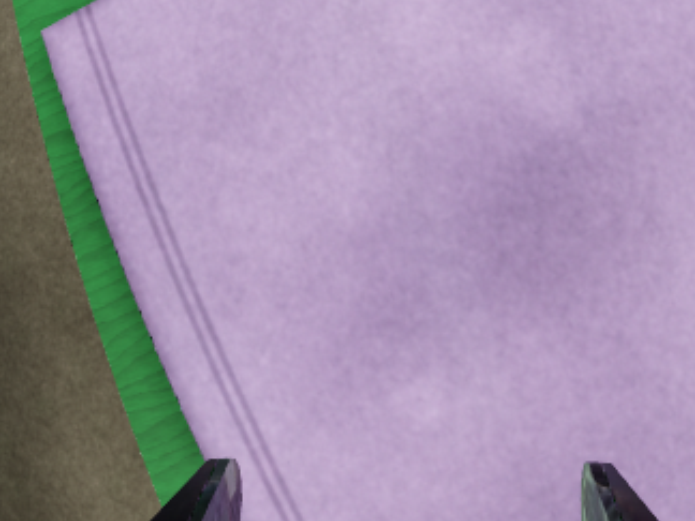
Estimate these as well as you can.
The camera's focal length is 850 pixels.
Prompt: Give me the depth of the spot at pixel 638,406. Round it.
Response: The depth is 22 cm.

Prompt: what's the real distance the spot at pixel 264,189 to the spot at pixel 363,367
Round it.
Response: The distance is about 6 cm.

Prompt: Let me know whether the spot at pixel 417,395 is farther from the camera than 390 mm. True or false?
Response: false

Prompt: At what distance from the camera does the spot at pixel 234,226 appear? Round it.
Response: Roughly 24 cm from the viewpoint.

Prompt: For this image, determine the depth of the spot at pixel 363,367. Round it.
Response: About 23 cm from the camera.

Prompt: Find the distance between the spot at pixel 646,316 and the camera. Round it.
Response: Around 22 cm.

